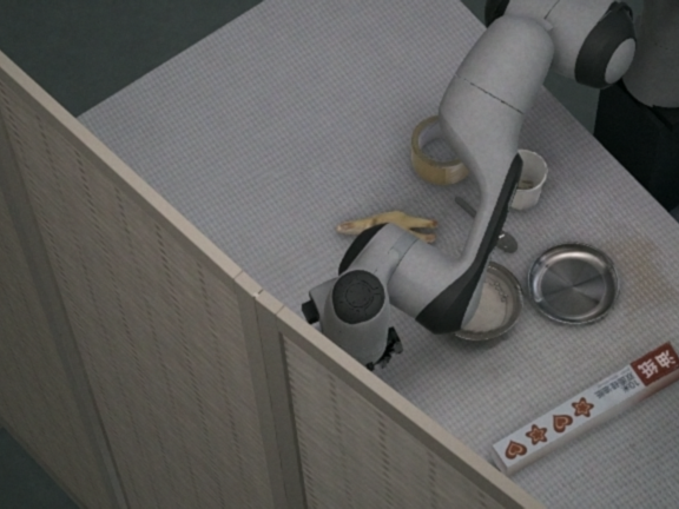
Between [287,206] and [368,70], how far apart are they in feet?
0.937

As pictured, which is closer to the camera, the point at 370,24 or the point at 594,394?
the point at 594,394

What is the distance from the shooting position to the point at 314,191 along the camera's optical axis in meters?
3.121

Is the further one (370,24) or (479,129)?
(370,24)

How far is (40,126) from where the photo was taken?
212.7 cm

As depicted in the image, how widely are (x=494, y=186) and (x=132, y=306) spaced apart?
1.779 ft

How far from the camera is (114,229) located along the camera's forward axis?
2.172 meters

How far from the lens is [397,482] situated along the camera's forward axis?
203.8cm

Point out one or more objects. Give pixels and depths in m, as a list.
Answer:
- metal bowl (505, 272): 2.997 m
- steel plate (564, 270): 3.038 m
- yellow tape roll (419, 159): 3.088 m

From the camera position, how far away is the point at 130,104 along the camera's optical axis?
126.43 inches

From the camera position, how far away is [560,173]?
10.245ft

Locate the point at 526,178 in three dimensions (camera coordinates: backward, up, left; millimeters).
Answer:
(-3109, 119, -291)

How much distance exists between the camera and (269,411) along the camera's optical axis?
2.160m

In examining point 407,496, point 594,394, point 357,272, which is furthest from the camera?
point 594,394

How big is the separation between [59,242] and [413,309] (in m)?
0.499

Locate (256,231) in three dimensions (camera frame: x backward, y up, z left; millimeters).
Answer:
(-3089, 36, 129)

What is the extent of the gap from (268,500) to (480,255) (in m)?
0.436

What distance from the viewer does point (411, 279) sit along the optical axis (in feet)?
8.585
